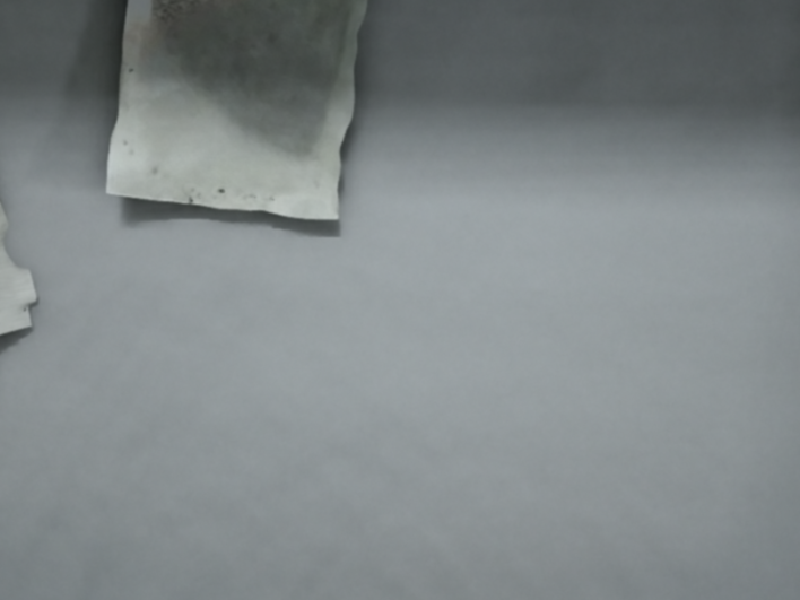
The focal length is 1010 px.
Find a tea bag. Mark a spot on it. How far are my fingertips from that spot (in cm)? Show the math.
Where the fingertips would meet: at (365, 574), depth ≈ 8.1 cm
Tea bag: at (278, 16), depth ≈ 27.6 cm
Ahead = object depth - fingertip depth = 27.6 - 8.1 = 19.5 cm
Right of the fingertips ≈ -2.7 cm
Down from the fingertips ≈ -9.7 cm
Straight-line distance = √(ahead² + right² + down²) = √(19.5² + (-2.7)² + (-9.7)²) = 21.9 cm
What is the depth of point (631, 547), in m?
0.32
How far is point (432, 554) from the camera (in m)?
0.32
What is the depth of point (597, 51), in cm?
28.1
